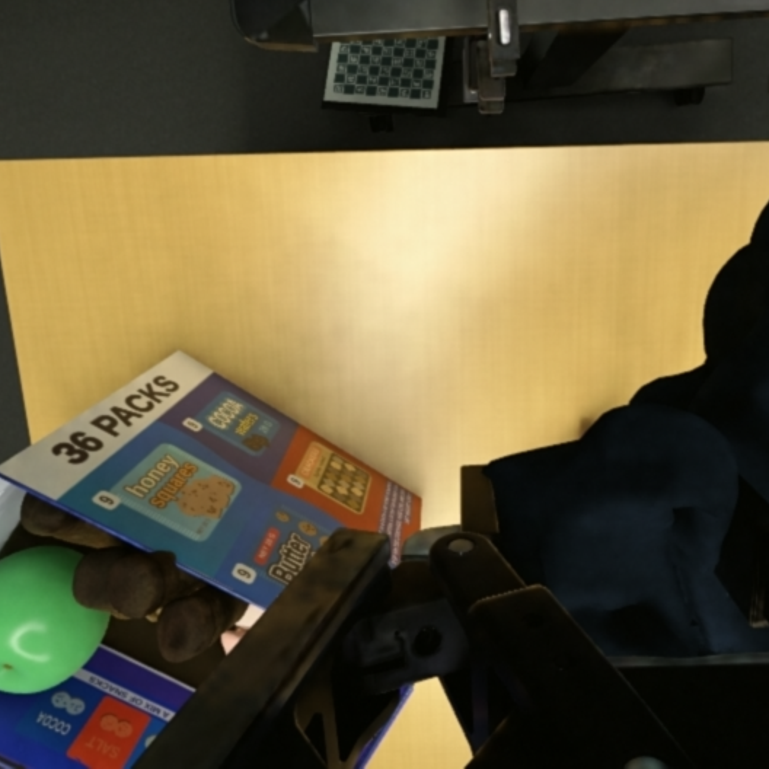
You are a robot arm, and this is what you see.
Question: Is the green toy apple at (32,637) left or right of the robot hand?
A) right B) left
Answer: B

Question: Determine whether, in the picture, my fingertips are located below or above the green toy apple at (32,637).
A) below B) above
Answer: B

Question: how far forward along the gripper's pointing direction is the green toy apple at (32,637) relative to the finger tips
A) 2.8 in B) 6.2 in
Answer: B

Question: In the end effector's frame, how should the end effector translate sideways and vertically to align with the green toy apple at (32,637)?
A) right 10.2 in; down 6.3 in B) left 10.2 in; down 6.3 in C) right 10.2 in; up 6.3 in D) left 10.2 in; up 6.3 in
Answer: B

